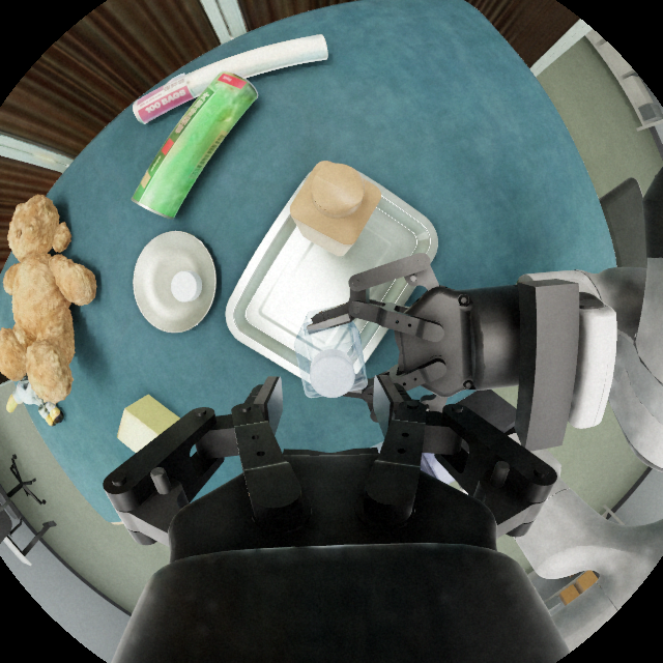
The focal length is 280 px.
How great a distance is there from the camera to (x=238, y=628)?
1.4 cm

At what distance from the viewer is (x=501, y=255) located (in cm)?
32.5

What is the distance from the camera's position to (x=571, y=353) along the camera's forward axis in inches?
3.85

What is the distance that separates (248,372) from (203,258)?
0.520 feet

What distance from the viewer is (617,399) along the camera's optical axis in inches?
4.27

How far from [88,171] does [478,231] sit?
2.036ft

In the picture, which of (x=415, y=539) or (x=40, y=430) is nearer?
(x=415, y=539)

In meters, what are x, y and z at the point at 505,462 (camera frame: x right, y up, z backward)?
(0.053, -0.040, -0.067)

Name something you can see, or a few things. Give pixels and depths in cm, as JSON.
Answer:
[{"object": "brown teddy bear", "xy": [32, 354], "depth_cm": 21.1}, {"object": "round plate", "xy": [171, 257], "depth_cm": 31.5}, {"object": "green chips can", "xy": [186, 141], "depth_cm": 23.0}]

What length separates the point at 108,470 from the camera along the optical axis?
1.283ft

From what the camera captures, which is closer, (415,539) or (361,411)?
(415,539)

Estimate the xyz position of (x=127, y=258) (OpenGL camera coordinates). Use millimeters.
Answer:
(-294, 105, -313)

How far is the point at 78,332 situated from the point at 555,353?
58.8 centimetres

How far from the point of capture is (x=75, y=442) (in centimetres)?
37.9

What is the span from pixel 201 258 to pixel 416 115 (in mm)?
347

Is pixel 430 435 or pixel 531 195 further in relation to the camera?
pixel 531 195

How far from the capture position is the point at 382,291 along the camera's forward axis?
331 mm

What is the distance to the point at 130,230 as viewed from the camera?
1.001 ft
